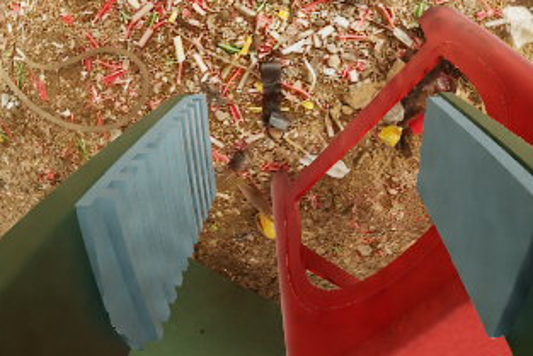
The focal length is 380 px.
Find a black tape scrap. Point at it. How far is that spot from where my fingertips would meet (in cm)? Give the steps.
Where the fingertips would meet: at (314, 145), depth ≈ 8.2 cm
Black tape scrap: at (269, 116), depth ≈ 35.3 cm
Ahead = object depth − fingertip depth = 35.3 − 8.2 = 27.1 cm
Right of the fingertips ≈ -3.2 cm
Down from the fingertips ≈ -3.7 cm
Distance = √(ahead² + right² + down²) = √(27.1² + (-3.2)² + (-3.7)²) = 27.5 cm
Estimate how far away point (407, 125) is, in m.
0.357
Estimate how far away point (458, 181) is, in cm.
6.0
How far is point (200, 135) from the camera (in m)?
0.074
